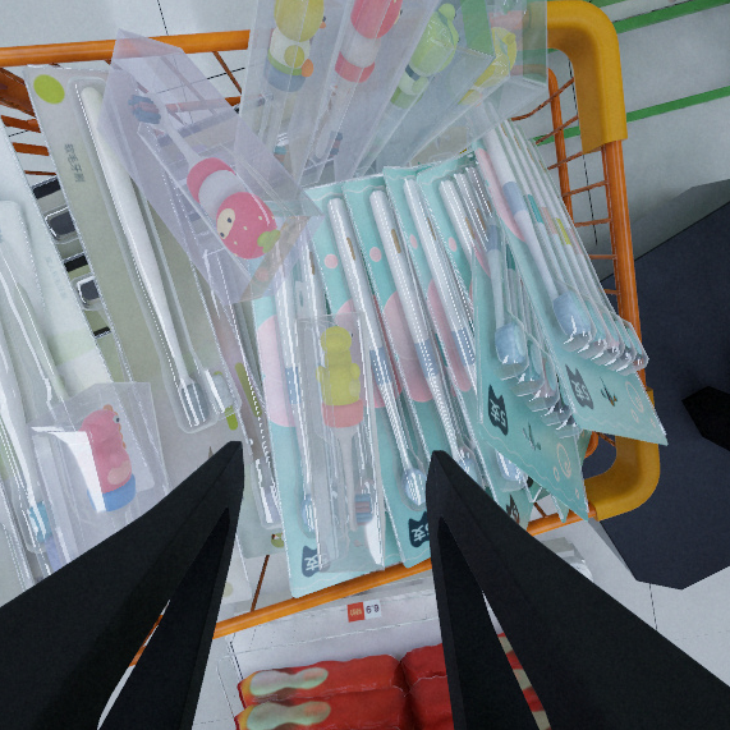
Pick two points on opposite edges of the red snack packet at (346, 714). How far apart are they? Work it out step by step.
Physical size ≈ 40.0 cm
Opposite edges: (237, 714), (411, 714)
Apparent size = 411 - 237 = 174 px
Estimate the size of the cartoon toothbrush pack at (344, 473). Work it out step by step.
Physical size ≈ 12.1 cm
Opposite edges: (328, 314), (354, 571)
Apparent size = sqrt((354 - 328)^2 + (571 - 314)^2) = 258 px
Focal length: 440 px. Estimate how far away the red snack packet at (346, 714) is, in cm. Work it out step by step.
Depth = focal length * physical size / apparent size = 440 * 40.0 / 174 = 101.1 cm
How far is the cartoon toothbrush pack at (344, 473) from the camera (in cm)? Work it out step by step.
Depth = focal length * physical size / apparent size = 440 * 12.1 / 258 = 20.6 cm
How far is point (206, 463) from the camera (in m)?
0.09
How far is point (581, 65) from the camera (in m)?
0.27
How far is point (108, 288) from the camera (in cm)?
24.1
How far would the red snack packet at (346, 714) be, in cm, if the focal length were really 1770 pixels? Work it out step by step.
Depth = focal length * physical size / apparent size = 1770 * 40.0 / 174 = 406.9 cm
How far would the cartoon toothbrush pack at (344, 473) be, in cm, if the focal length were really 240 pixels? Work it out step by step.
Depth = focal length * physical size / apparent size = 240 * 12.1 / 258 = 11.3 cm
